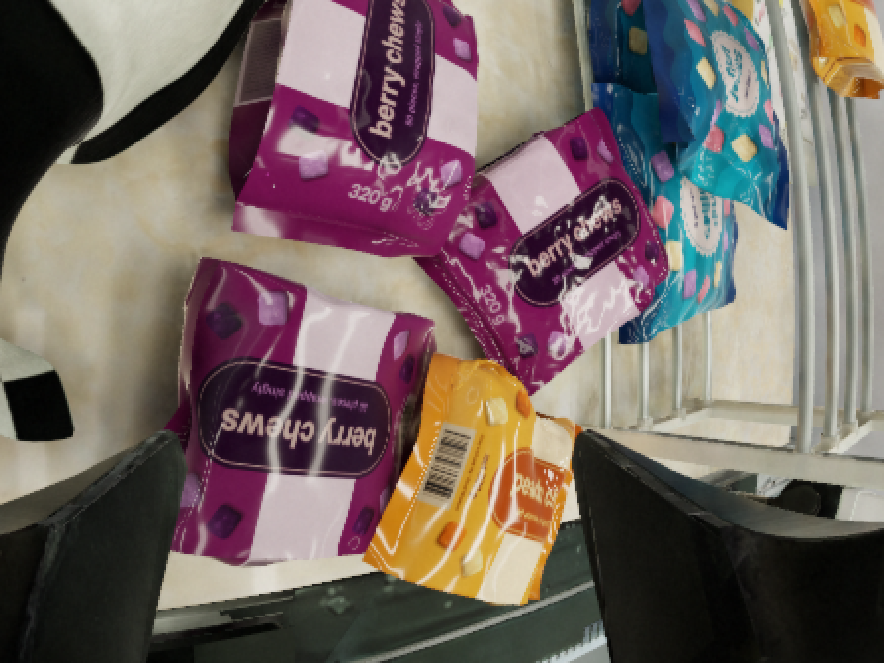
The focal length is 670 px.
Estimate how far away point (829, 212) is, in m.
0.37
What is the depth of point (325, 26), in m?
0.31
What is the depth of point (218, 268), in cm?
29.2
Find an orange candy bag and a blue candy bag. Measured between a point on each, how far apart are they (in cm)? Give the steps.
Orange candy bag: pixel (445, 531), depth ≈ 34.5 cm
Blue candy bag: pixel (679, 8), depth ≈ 41.8 cm
Difference across the image ≈ 39.1 cm
Depth difference = 41.8 - 34.5 = 7.3 cm
Distance = √(difference across the image² + depth difference²) = √(39.1² + 7.3²) = 39.8 cm
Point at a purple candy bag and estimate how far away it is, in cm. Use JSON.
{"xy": [309, 111], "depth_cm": 30.9}
